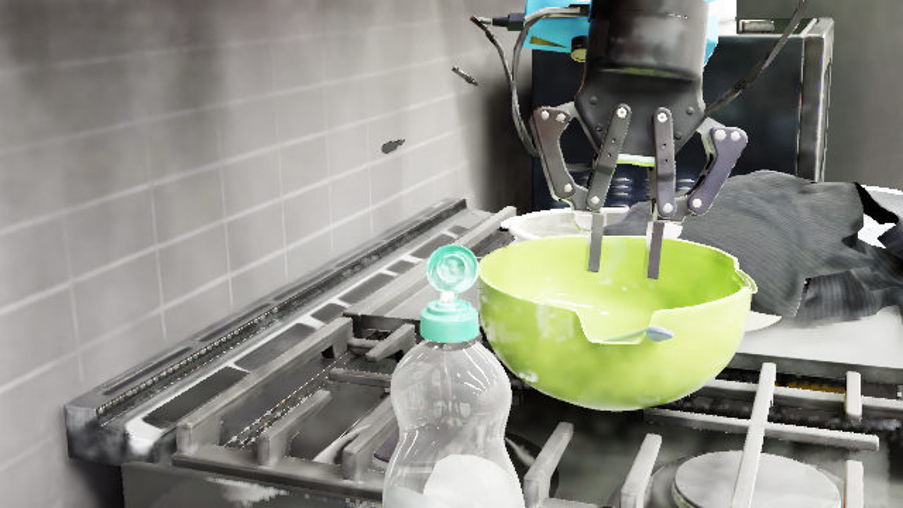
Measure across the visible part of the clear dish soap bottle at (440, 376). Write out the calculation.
Physical size ≈ 5.9 cm
Edges: (392, 376), (507, 376)
Size in the image = 507 - 392 = 115 px
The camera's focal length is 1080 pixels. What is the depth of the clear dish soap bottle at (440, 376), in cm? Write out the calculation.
Depth = focal length × physical size / size in the image = 1080 × 5.9 / 115 = 55.4 cm
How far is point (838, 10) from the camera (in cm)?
183.5
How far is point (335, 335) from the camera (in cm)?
88.4
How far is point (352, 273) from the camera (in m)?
1.06
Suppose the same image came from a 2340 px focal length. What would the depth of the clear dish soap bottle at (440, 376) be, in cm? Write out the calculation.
Depth = focal length × physical size / size in the image = 2340 × 5.9 / 115 = 120.1 cm
